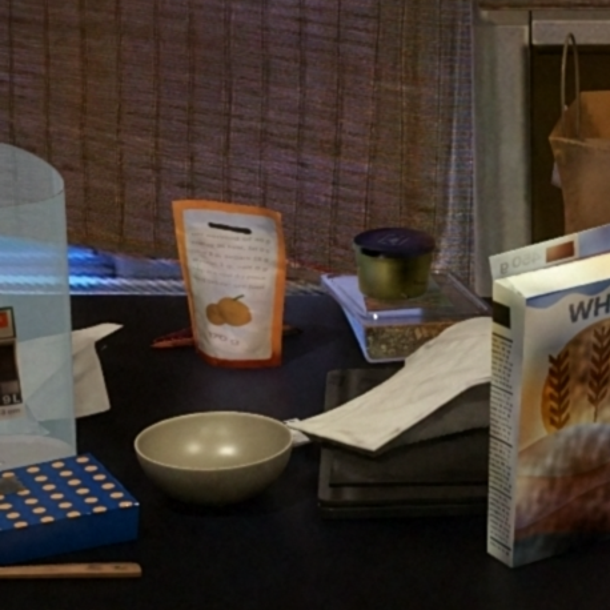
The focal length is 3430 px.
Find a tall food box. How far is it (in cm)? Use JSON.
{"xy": [549, 388], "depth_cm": 334.9}
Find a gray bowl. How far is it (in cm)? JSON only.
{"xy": [248, 465], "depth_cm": 350.6}
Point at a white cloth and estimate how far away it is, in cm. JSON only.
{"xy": [448, 372], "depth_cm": 369.5}
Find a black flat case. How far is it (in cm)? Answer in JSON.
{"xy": [410, 508], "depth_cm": 351.6}
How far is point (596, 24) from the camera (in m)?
4.62
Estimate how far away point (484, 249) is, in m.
4.75
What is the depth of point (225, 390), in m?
3.88
